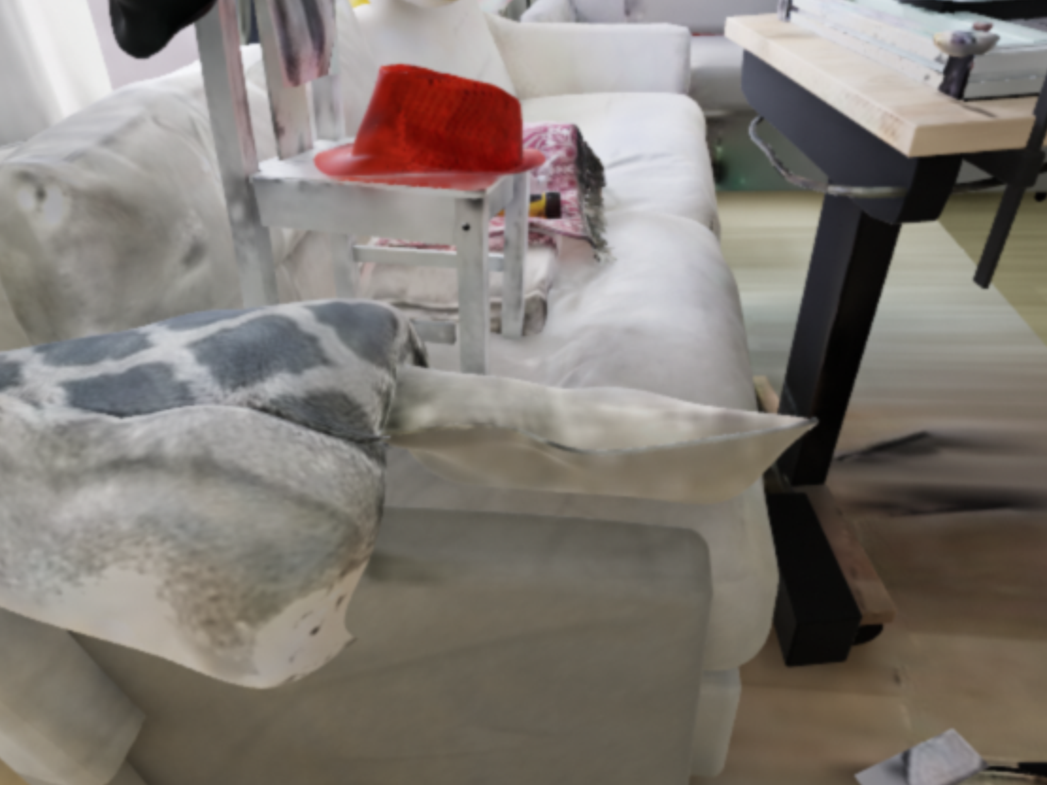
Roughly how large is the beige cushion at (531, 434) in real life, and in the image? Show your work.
Physical size: about 26.9 cm
Endpoints: (387, 419), (775, 460)
Size in the image = sqrt((775 - 387)^2 + (460 - 419)^2) = 390 px
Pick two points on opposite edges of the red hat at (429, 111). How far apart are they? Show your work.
Physical size: about 10.5 cm
Endpoints: (429, 70), (429, 173)
Size in the image = 173 - 70 = 103 px
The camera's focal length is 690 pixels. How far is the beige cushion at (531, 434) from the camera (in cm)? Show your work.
Distance = focal length * physical size / size in the image = 690 * 26.9 / 390 = 47.6 cm
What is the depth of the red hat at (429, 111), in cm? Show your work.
Distance = focal length * physical size / size in the image = 690 * 10.5 / 103 = 70.3 cm
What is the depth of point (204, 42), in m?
0.67
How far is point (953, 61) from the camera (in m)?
0.64
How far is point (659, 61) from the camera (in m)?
2.09
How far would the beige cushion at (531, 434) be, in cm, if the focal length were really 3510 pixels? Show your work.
Distance = focal length * physical size / size in the image = 3510 * 26.9 / 390 = 242.1 cm
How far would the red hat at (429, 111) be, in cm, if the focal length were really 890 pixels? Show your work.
Distance = focal length * physical size / size in the image = 890 * 10.5 / 103 = 90.7 cm
